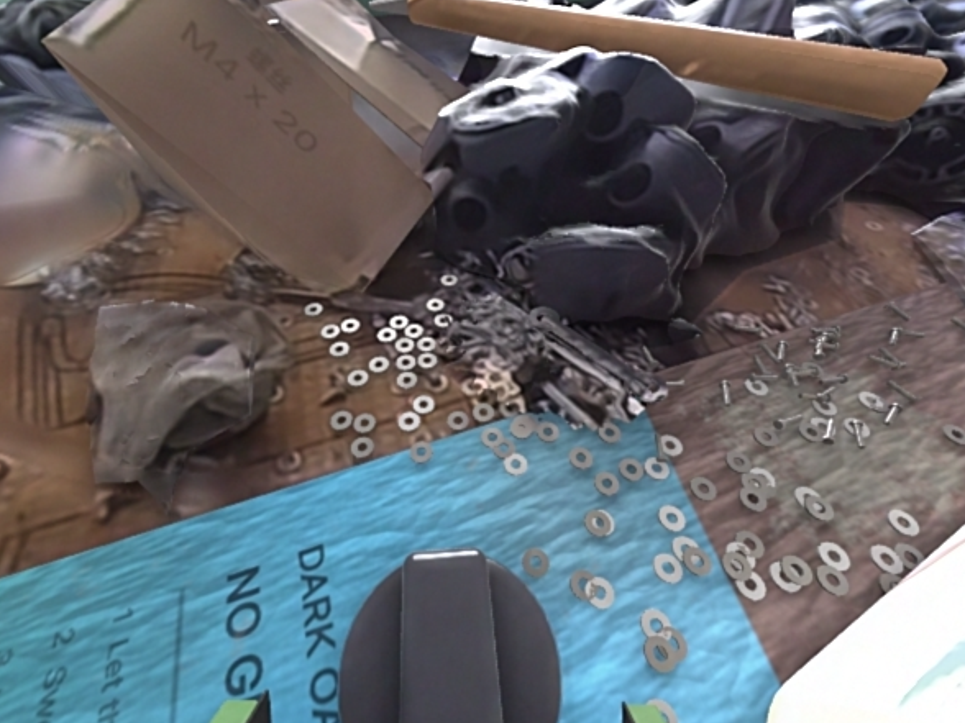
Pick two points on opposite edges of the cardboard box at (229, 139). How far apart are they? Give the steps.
True span ≈ 11.7 cm
Edge pixels: (176, 191), (308, 64)
Apparent span = √((308 - 176)² + (191 - 64)²) = 183 px
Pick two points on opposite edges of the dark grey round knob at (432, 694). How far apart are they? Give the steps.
True span ≈ 5.8 cm
Edge pixels: (338, 703), (562, 682)
Apparent span = √((562 - 338)² + (703 - 682)²) = 225 px
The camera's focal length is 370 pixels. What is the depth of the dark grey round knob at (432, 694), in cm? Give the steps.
Distance = focal length × true span / apparent span = 370 × 5.8 / 225 = 9.5 cm
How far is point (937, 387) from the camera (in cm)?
17.2
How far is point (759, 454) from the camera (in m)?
0.15
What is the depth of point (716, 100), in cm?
21.5
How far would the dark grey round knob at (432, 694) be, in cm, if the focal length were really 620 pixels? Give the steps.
Distance = focal length × true span / apparent span = 620 × 5.8 / 225 = 16.0 cm
